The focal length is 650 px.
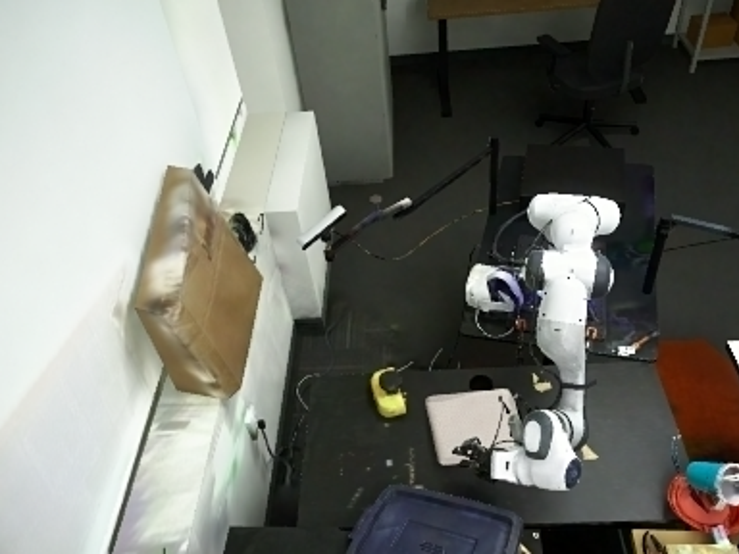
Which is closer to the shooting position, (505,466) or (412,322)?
(505,466)

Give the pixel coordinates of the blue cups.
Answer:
(707,476)

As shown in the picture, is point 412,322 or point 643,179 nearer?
point 643,179

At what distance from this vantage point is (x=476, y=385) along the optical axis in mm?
2043

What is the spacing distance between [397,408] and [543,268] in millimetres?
610

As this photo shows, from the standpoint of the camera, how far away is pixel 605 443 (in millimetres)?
1785

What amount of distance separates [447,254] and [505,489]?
1.883 m

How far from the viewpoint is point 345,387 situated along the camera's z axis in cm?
201.2

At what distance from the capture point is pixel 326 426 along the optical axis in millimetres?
1920

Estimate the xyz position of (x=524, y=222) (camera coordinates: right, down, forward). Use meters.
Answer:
(0.587, -0.207, 2.457)

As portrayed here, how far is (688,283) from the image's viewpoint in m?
3.153

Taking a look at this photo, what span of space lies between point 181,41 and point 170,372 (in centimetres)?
124.1

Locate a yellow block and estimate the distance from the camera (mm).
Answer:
[387, 408], 1888 mm

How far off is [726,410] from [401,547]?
1.759 metres

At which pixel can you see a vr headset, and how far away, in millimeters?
(478, 293), 2113 millimeters

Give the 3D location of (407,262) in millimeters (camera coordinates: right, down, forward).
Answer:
(200, -76, 3464)

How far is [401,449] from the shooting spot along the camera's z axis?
1.839 m

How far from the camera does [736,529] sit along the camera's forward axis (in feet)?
5.035

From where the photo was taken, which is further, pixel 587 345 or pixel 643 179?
pixel 643 179

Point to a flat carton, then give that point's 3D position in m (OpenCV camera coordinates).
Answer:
(208, 352), at (-0.468, 0.222, 1.910)

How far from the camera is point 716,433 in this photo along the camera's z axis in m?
2.557
